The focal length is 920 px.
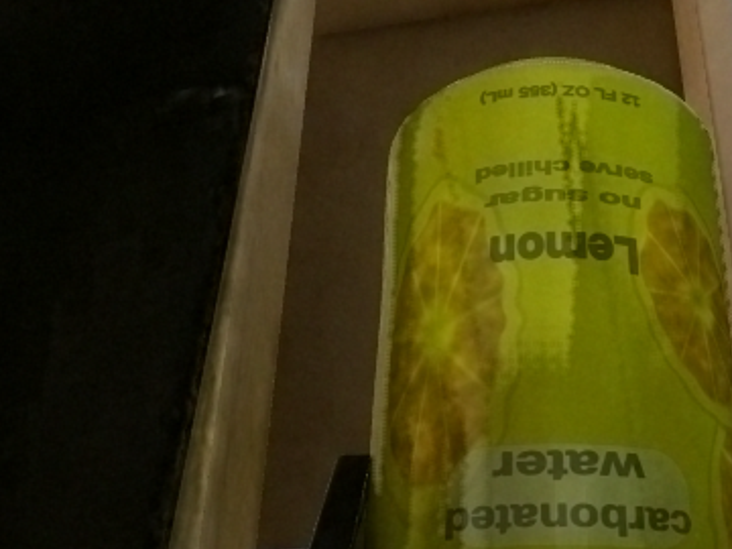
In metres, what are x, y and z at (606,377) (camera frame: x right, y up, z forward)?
(0.036, -0.015, 0.132)

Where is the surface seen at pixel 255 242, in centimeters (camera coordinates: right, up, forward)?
(-2.5, 0.7, 22.1)

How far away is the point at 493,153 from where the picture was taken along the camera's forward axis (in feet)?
0.51

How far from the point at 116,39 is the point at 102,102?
0.068 ft

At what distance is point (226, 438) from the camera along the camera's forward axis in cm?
19.9

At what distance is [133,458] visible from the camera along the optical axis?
19.4 centimetres

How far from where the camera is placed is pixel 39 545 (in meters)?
0.19

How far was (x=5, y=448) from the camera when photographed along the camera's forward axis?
0.20 meters

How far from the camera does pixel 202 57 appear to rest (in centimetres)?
24.1

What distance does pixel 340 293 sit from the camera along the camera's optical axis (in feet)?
1.27

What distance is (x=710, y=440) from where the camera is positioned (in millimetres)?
133

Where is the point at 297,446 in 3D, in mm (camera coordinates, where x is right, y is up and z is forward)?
(-25, -66, 361)

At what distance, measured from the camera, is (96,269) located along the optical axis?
0.22 m
